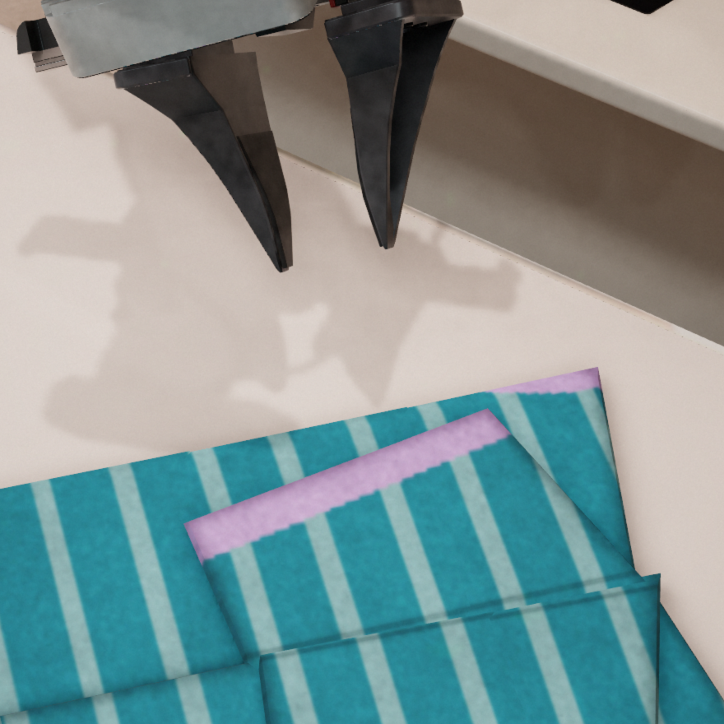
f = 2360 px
Between the spot at pixel (57,657) and the spot at pixel (530,77), the one lying at greater depth is the spot at pixel (530,77).
A straight line from the spot at pixel (300,469) to the spot at pixel (84,233) would be 13.3 cm long.
Seen from the camera, the spot at pixel (342,425) lies at a depth of 77.3 cm.
Weighing the spot at pixel (300,469) against the spot at pixel (240,11) for camera distance, the nearer is the spot at pixel (240,11).
The distance between the lens and the spot at pixel (84,233) is 83.2 cm.
Along the camera's viewing axis, the spot at pixel (583,672) is 71.1 cm out.
The spot at pixel (583,672) lies at a distance from the spot at pixel (342,425) of about 12.0 cm.
